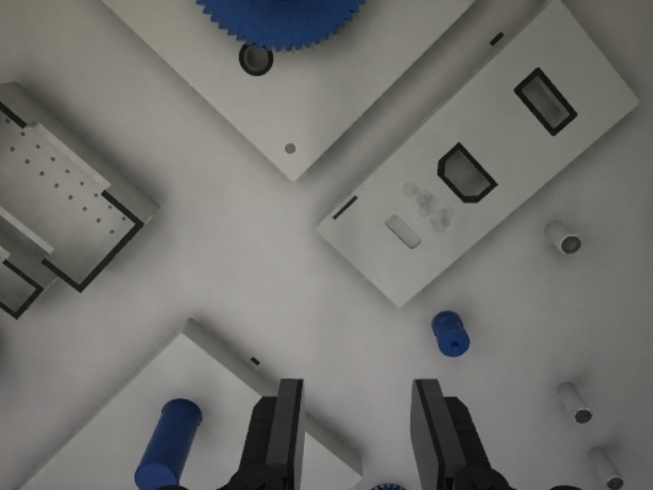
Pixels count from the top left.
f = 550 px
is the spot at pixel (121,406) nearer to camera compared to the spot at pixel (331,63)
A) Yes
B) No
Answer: B)
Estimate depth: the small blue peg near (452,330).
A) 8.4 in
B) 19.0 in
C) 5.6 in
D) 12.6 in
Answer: A)
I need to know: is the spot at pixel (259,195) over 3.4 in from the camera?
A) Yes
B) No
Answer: A)
